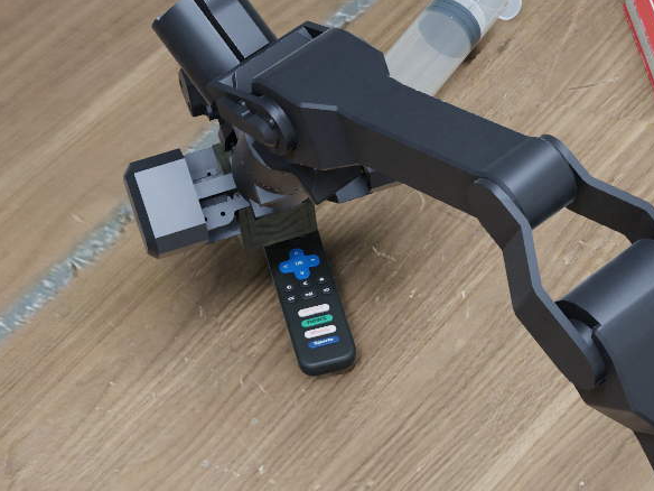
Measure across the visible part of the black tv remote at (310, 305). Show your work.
Real size: about 4.1 cm
Opposite edges: (283, 314), (339, 297)
Size in the image = sqrt((339 - 283)^2 + (314 - 297)^2) = 59 px
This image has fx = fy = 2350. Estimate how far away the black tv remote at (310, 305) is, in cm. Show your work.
Distance = focal length * real size / size in the image = 2350 * 4.1 / 59 = 163.3 cm
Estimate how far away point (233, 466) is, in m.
1.541
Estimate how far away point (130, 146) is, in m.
1.744
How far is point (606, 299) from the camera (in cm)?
116.2
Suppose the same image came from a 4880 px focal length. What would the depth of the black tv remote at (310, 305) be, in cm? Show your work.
Distance = focal length * real size / size in the image = 4880 * 4.1 / 59 = 339.1 cm
